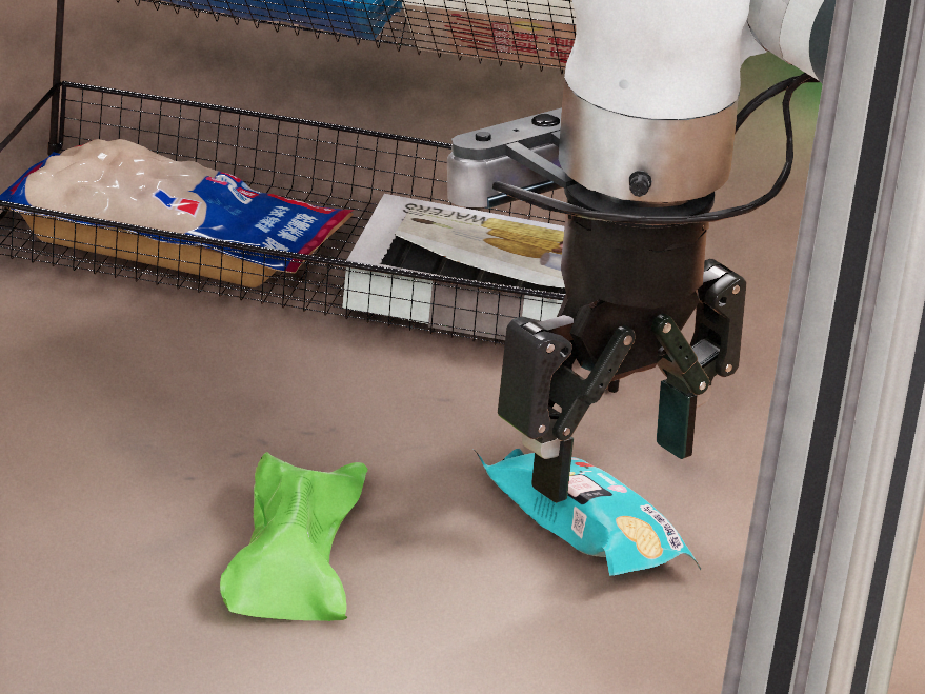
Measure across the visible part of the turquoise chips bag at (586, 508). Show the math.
Real size ≈ 4.5 cm
Edge pixels: (564, 540), (611, 475)
Size in the image = √((611 − 564)² + (540 − 475)²) = 80 px
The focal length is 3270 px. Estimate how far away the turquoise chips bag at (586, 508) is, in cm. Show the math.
Depth = focal length × real size ÷ size in the image = 3270 × 4.5 ÷ 80 = 183.9 cm
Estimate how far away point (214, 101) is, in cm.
219.7
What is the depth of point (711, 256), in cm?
206.7
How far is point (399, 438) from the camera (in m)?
1.83
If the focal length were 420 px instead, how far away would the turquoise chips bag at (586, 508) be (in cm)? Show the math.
Depth = focal length × real size ÷ size in the image = 420 × 4.5 ÷ 80 = 23.6 cm
